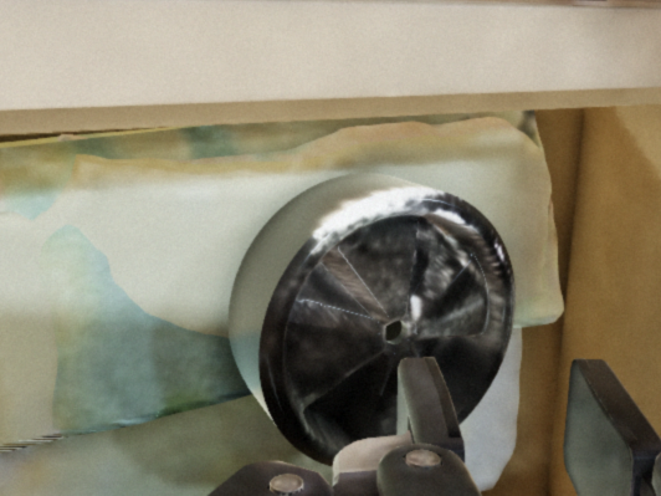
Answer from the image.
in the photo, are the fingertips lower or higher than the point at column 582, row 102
lower

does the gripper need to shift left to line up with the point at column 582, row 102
no

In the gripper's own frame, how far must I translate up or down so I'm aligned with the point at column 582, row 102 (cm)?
up by 5

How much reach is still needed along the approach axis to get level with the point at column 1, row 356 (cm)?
6

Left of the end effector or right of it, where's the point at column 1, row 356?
left

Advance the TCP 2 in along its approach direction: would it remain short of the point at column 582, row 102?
yes

